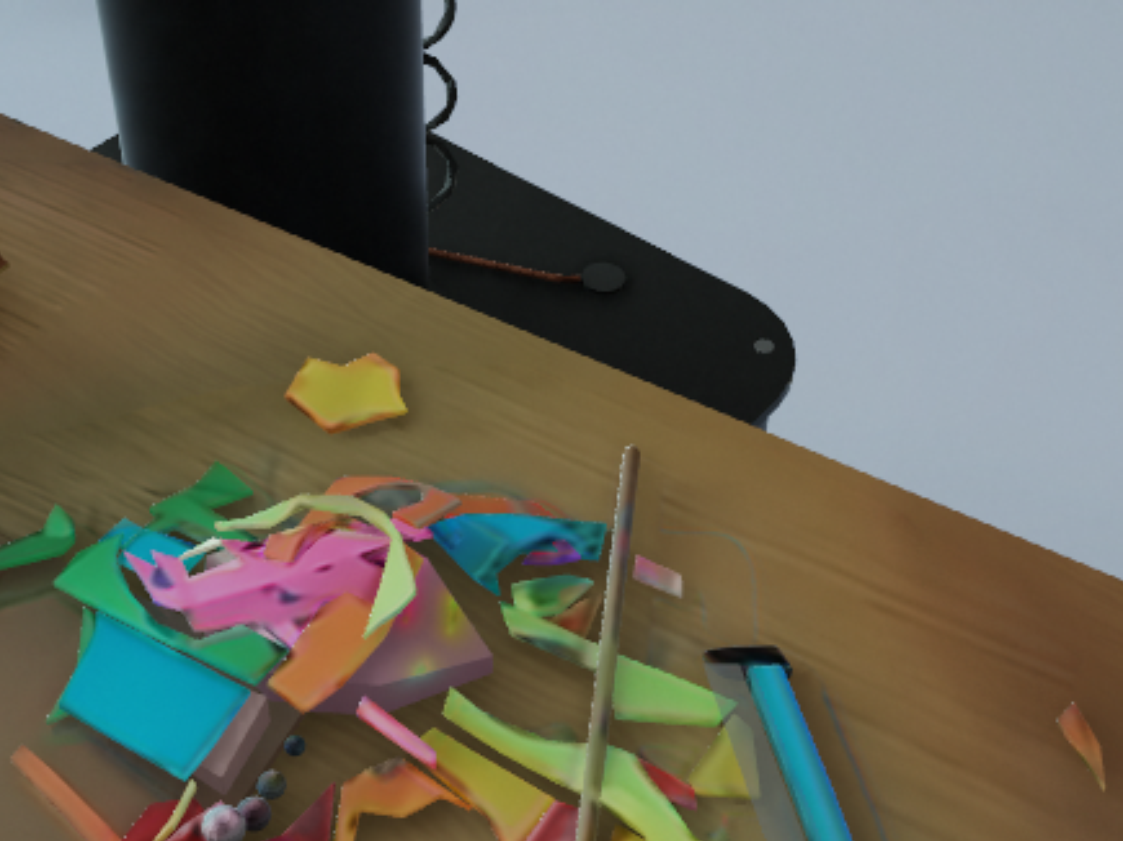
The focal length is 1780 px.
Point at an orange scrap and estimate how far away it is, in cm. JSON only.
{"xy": [336, 641], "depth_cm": 49.0}
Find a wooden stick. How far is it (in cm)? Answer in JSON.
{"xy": [610, 604], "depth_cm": 51.8}
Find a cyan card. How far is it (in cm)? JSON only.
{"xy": [176, 690], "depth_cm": 48.2}
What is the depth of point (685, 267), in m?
1.133
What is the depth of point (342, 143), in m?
0.866
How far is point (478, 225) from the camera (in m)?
1.150
